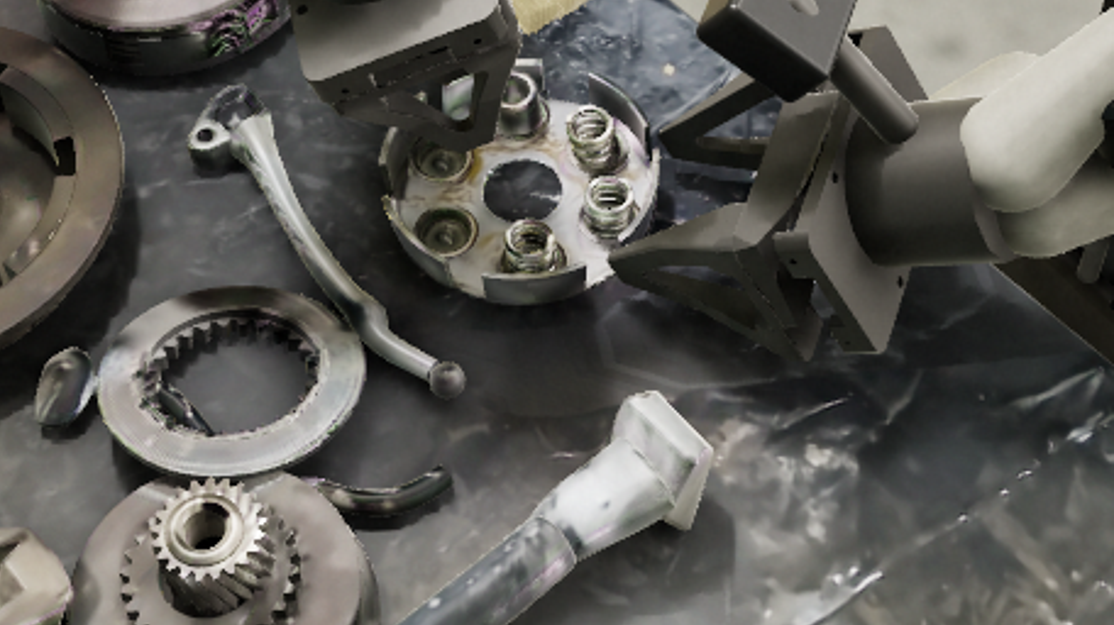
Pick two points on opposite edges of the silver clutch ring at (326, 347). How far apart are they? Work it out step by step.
True size ≈ 9.5 cm
Edge pixels: (97, 384), (364, 384)
Size in the image = 364 - 97 = 267 px
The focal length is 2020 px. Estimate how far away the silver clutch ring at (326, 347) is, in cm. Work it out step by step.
Distance from the camera = focal length × true size / size in the image = 2020 × 9.5 / 267 = 71.9 cm
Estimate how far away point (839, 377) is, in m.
0.74
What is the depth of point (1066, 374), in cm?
73.2
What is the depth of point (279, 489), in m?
0.69
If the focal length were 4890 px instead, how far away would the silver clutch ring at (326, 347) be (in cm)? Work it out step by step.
Distance from the camera = focal length × true size / size in the image = 4890 × 9.5 / 267 = 174.0 cm
